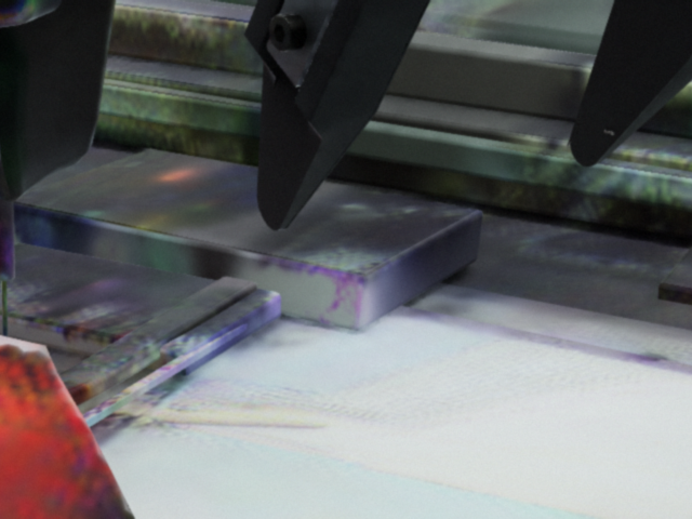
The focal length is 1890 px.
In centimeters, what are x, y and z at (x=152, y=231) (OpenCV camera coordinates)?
(-7.0, -1.0, 69.2)

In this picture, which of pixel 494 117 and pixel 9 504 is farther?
pixel 494 117

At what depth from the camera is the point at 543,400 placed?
2.021ft

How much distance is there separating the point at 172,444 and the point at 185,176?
20.6 centimetres

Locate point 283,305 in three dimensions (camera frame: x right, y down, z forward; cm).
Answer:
(-2.2, 1.6, 67.5)

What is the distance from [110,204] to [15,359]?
0.30 metres

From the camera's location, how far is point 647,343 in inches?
26.51

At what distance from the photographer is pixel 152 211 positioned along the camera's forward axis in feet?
2.34

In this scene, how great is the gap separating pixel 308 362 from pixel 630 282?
163 millimetres

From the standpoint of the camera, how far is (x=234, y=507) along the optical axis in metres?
0.54

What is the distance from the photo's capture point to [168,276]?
68.6 centimetres

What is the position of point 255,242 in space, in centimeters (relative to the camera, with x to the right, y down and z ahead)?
(-3.3, -0.6, 68.5)

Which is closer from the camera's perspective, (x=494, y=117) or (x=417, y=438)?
(x=417, y=438)

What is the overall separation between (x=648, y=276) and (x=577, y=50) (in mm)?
204

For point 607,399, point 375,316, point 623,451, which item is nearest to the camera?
point 623,451

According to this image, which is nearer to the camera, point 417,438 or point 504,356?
point 417,438

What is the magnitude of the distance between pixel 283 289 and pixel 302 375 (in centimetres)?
5.3

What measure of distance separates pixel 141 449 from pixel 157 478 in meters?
0.02

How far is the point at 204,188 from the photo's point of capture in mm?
746

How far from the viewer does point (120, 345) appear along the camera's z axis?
0.62 metres

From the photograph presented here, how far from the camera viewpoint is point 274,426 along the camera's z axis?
1.933 feet

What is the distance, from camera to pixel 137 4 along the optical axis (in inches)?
35.58

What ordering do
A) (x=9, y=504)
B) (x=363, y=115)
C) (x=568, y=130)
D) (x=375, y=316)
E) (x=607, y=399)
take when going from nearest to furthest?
1. (x=363, y=115)
2. (x=9, y=504)
3. (x=607, y=399)
4. (x=375, y=316)
5. (x=568, y=130)
